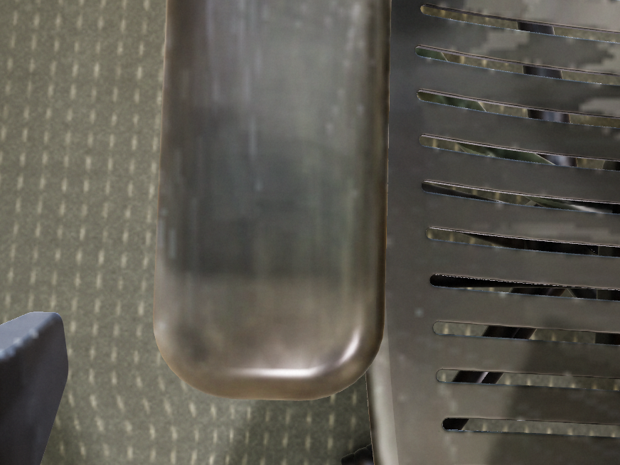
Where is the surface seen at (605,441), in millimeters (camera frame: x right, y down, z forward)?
(164, 116, 415)

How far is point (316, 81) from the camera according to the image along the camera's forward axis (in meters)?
0.167

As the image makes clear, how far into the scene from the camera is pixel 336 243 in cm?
16.6

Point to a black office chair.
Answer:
(259,70)

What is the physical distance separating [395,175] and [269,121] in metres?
0.246

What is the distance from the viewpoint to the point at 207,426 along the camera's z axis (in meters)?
0.861

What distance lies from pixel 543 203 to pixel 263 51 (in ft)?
1.252

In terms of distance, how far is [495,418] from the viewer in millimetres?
407

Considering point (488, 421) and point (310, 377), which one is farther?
point (488, 421)

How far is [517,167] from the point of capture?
1.419 ft

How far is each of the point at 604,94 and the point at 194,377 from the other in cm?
36.2

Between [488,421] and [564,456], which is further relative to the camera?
[488,421]

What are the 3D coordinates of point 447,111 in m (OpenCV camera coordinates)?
(0.077, -0.068, 0.424)

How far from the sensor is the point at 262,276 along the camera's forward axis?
0.165m

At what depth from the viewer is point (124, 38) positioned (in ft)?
2.930

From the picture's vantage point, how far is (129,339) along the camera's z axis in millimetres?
868

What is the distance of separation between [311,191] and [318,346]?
3.4 cm
